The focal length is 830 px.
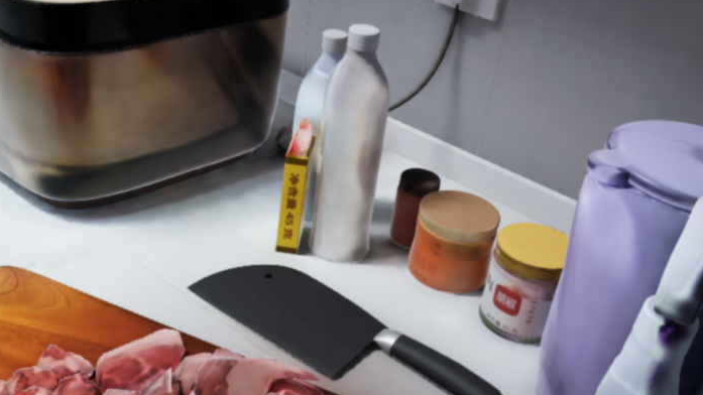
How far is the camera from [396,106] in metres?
1.000

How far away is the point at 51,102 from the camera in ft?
2.658

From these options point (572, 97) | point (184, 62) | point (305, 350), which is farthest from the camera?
point (572, 97)

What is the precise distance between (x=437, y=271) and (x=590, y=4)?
331mm

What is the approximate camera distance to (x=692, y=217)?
492 millimetres

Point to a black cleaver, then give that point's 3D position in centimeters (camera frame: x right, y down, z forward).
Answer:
[281,306], at (-6.6, 10.4, 79.0)

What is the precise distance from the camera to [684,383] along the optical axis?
0.624 meters

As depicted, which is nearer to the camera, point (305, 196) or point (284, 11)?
point (305, 196)

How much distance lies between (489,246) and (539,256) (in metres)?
0.081

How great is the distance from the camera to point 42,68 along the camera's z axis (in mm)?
793

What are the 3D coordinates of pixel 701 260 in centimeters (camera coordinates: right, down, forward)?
(19.8, 3.6, 46.5)

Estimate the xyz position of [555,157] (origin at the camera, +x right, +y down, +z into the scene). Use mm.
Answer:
(239, -47, 970)

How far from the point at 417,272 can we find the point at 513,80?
27.3cm

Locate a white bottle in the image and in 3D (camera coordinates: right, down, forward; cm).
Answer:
(340,238), at (-1.2, 4.2, 86.2)

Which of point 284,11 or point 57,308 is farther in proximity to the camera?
point 284,11

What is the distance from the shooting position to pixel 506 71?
974 mm

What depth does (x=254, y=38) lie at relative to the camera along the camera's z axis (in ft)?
3.051

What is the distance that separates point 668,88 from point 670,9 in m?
0.081

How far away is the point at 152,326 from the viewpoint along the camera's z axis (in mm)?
716
